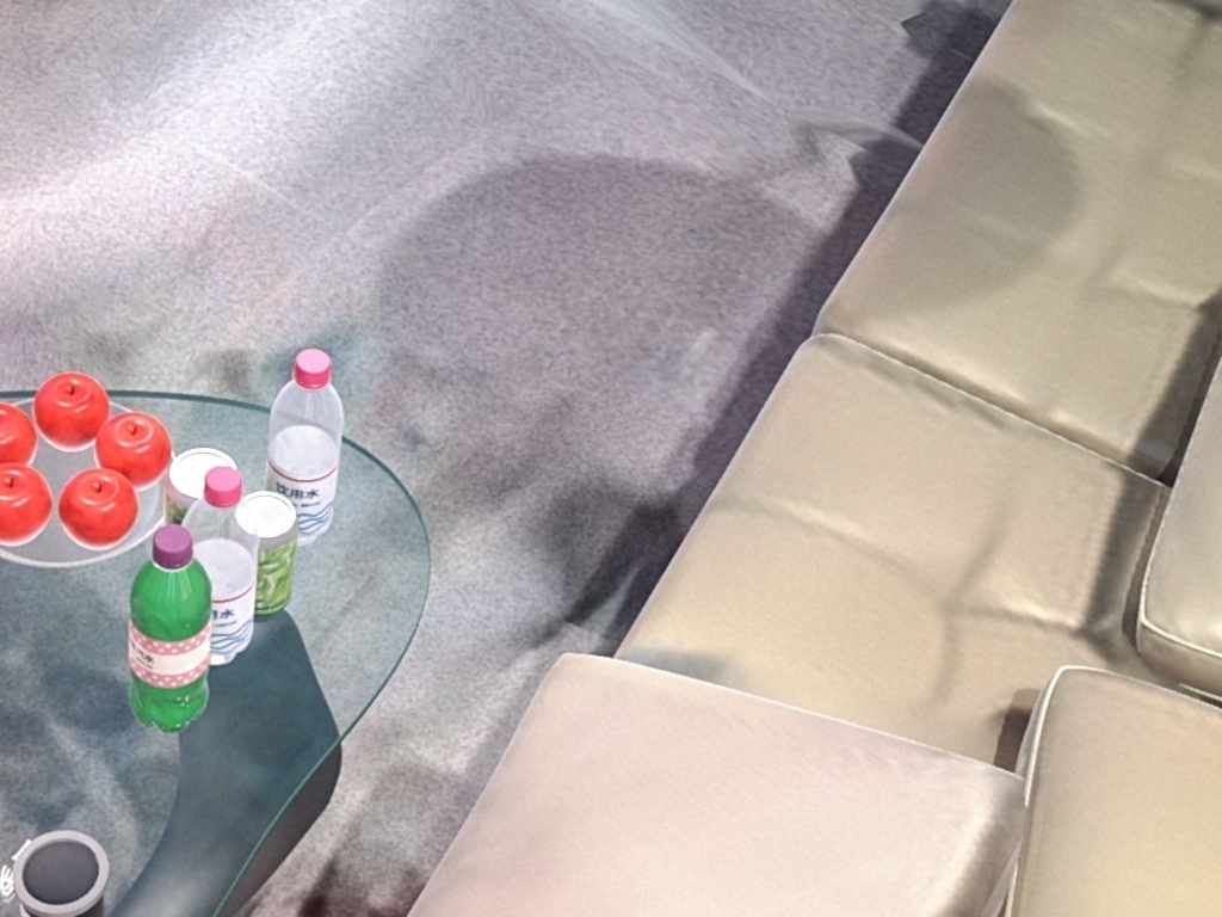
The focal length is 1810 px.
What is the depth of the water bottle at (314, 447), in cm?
155.9
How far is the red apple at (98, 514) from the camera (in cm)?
162.9
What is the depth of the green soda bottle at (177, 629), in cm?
137.4
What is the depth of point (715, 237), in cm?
269.9
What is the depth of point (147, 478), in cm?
164.6
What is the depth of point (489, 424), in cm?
235.5
